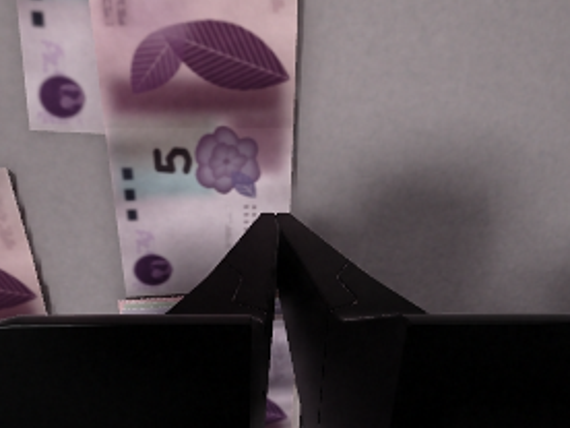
Quick sanity check: the spot at 83,79 more than 0.062 m out from the camera? True or false? True
Tell me how far into the scene the spot at 240,73 sits, measured from the camera. Roughly is fine. Approx. 0.11 m
Looking at this photo, what's the depth of the spot at 476,199? Roughly is fine. Approx. 0.16 m
Work out how far the spot at 521,187 is from the camera's viewpoint. Roughly is fine. Approx. 0.16 m
Quick one: depth of the spot at 85,311? Roughly is fine. Approx. 0.15 m
From where this photo was taken, how far away is the spot at 224,120? Roughly is fine. Approx. 0.12 m
